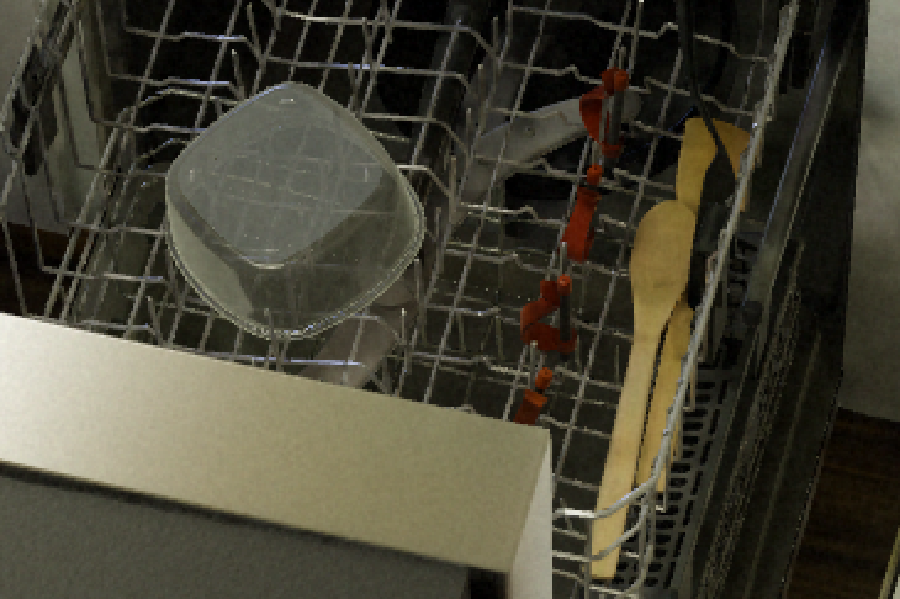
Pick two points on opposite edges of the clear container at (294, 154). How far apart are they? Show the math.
Real size ~ 16.8 cm
Edge pixels: (212, 125), (363, 307)
Size in the image = sqrt((363 - 212)**2 + (307 - 125)**2) = 236 px
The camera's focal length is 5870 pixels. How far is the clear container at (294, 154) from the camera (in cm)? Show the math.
Depth = focal length * real size / size in the image = 5870 * 16.8 / 236 = 417.9 cm
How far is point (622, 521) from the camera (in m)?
4.094
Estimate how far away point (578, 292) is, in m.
4.614
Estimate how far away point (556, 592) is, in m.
4.507
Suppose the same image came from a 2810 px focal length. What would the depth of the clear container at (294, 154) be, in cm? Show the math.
Depth = focal length * real size / size in the image = 2810 * 16.8 / 236 = 200.0 cm
